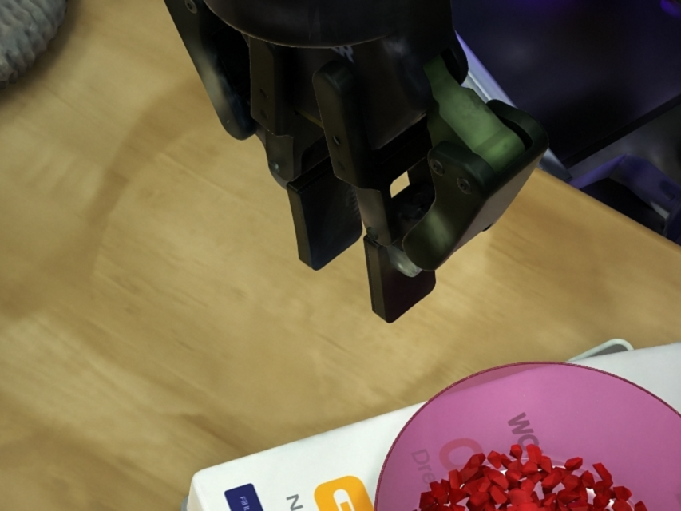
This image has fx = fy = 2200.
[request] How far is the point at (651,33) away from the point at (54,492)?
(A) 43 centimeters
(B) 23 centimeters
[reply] A
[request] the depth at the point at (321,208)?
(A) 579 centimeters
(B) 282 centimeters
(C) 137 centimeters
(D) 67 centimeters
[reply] D
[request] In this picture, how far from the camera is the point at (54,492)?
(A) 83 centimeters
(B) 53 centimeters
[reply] A
